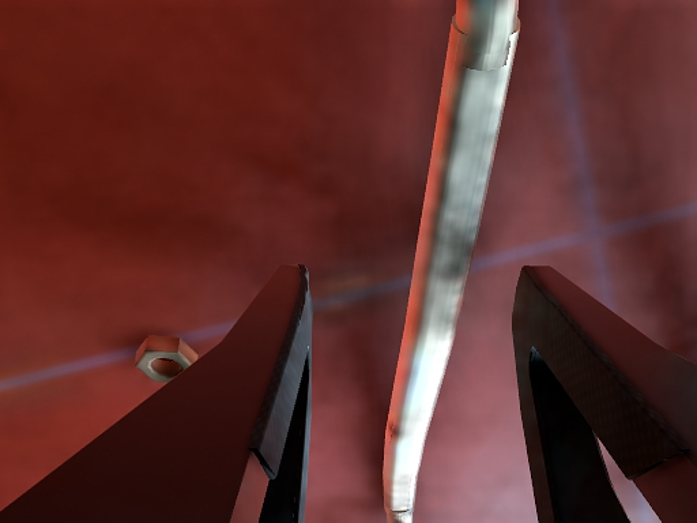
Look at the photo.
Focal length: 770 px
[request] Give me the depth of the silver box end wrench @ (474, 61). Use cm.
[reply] 8.7 cm
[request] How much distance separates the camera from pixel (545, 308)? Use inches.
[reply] 4.4 in
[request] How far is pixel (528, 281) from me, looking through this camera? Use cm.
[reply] 12.1 cm
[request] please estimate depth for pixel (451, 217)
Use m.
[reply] 0.108 m
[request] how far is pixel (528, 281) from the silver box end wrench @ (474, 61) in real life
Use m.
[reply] 0.044 m
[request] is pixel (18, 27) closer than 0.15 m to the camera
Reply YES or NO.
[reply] YES
